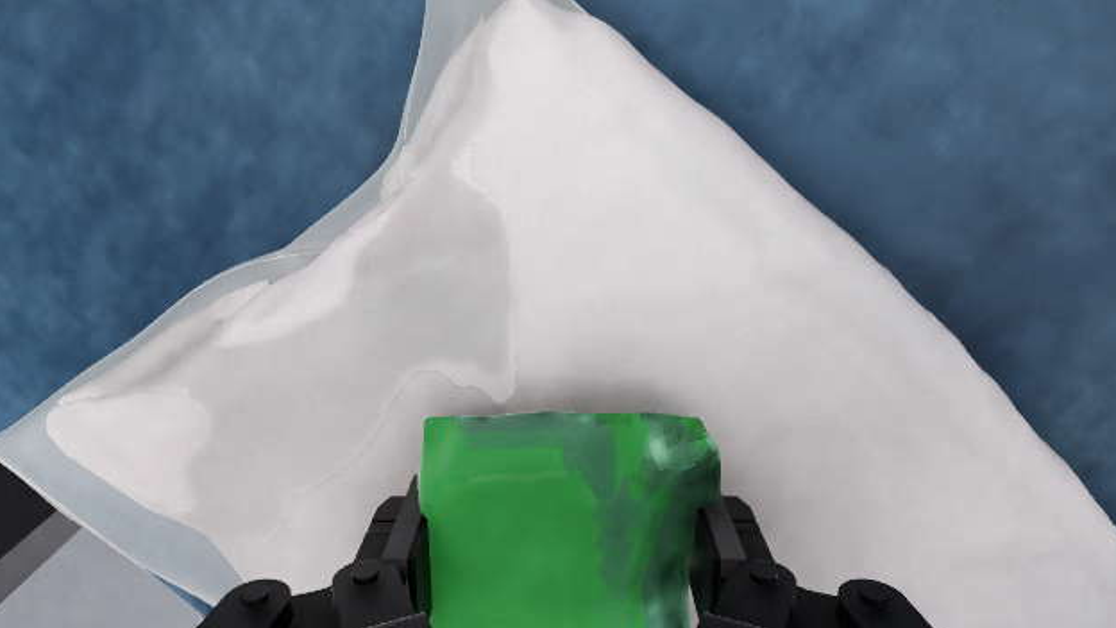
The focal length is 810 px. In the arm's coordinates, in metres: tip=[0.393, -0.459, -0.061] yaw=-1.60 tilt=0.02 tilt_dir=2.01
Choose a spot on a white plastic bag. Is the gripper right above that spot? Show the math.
White plastic bag: pixel (274, 444)
Spot straight below the gripper: (564, 499)
Gap right in the picture ≈ -0.070 m
Gap up in the picture ≈ 0.015 m
Picture right, in the arm's axes = (cos(yaw), sin(yaw)) = (cos(-1.60), sin(-1.60)) = (-0.029, -1.000)
Picture up, in the arm's axes = (-sin(yaw), cos(yaw)) = (1.000, -0.029)
Move = gap right × picture right + gap up × picture up = -0.070 × (-0.029, -1.000) + 0.015 × (1.000, -0.029) = (0.017, 0.070) m
Goal = tip + move = (0.393, -0.459) + (0.017, 0.070) = (0.410, -0.389) m
Length of the move = √(0.017² + 0.070²) = 0.072 m
Lined up (within 0.02 m)? 0.072 ≥ 0.02, so no
